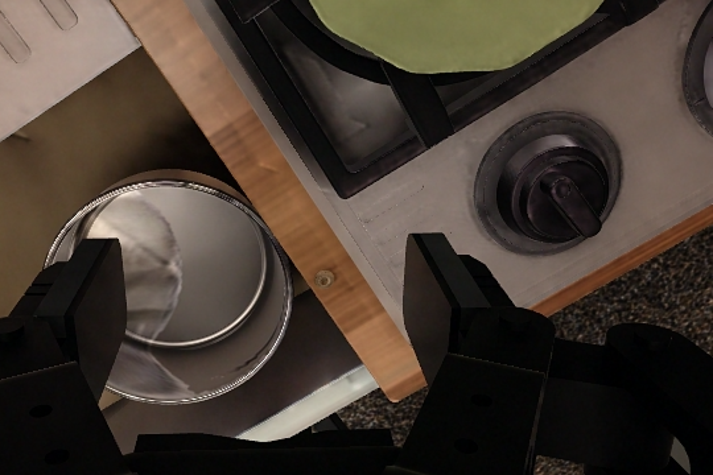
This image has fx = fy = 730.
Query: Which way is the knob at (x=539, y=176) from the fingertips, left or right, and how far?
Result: Right by 8.4 centimetres.
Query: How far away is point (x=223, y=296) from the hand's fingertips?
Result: 16.3 centimetres.
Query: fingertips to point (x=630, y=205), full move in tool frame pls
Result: Right by 12.3 centimetres / down by 1.5 centimetres / forward by 8.8 centimetres.
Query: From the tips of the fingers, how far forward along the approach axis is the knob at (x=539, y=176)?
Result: 7.2 centimetres.
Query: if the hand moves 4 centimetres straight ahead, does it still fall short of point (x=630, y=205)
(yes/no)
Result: Yes.
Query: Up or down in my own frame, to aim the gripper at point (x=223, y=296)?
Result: Down.
